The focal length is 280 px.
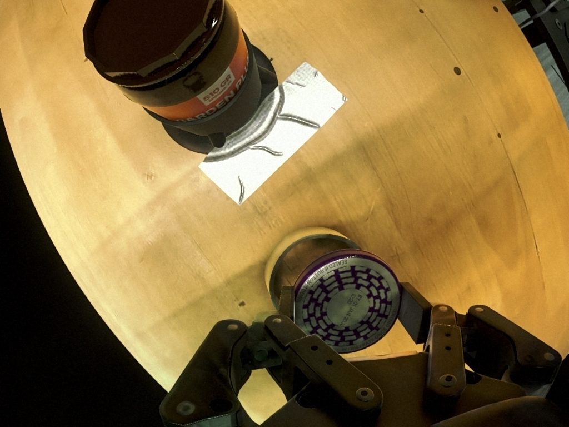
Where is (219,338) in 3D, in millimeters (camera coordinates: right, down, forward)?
(-25, 48, 97)

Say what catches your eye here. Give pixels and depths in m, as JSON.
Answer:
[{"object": "tape roll", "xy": [280, 253], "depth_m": 0.209}]

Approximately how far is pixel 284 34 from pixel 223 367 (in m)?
0.241

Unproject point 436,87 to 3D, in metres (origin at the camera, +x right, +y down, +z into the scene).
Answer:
(0.140, -0.116, 0.211)

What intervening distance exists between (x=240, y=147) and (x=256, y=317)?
136 millimetres

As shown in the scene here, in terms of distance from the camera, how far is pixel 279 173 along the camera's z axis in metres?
0.221

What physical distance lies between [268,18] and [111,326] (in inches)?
13.38

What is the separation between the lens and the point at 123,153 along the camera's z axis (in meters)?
0.217

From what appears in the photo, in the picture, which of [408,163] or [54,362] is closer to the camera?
[408,163]

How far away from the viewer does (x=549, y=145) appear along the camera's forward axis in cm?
21.6

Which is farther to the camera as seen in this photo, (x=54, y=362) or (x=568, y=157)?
(x=54, y=362)

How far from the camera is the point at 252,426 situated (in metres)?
0.063

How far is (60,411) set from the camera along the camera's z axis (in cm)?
25.7

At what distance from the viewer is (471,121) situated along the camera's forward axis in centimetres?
21.5

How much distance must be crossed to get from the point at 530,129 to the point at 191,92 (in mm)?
336

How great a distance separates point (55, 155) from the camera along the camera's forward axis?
21.6 cm

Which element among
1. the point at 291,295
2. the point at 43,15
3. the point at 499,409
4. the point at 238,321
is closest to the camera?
the point at 499,409

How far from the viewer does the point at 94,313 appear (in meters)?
0.453
